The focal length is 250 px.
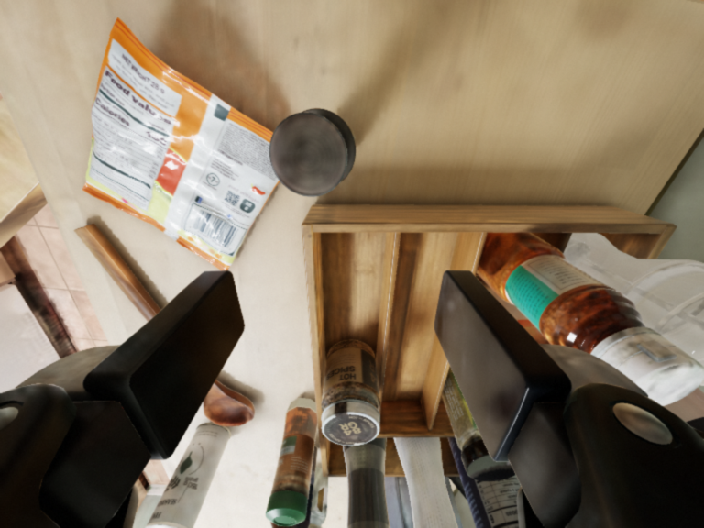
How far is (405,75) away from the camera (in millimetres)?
179

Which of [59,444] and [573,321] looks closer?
[59,444]

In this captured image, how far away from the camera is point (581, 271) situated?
145mm

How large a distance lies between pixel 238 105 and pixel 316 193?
17.4cm

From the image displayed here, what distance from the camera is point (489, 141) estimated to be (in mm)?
199

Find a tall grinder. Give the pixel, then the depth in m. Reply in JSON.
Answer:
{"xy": [308, 158], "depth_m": 0.063}

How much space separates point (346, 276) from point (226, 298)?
0.182 metres

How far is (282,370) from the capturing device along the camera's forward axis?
0.321 metres

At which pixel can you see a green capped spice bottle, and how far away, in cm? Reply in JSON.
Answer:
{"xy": [300, 447], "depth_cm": 29.2}

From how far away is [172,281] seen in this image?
0.259 meters

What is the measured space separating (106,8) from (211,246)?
0.545ft

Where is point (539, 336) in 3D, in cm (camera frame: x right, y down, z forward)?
(12.6, 4.9, 16.9)

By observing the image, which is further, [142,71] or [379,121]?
[379,121]

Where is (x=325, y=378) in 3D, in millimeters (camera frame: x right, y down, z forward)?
(-26, 116, 254)

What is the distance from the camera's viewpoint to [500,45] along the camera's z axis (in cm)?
17.2

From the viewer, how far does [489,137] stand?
0.198 m

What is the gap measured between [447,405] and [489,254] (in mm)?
167

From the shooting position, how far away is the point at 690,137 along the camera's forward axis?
0.650ft

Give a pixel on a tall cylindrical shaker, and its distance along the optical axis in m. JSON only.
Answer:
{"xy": [188, 497], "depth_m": 0.301}

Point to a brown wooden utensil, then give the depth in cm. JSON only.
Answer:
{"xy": [142, 297], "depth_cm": 25.4}
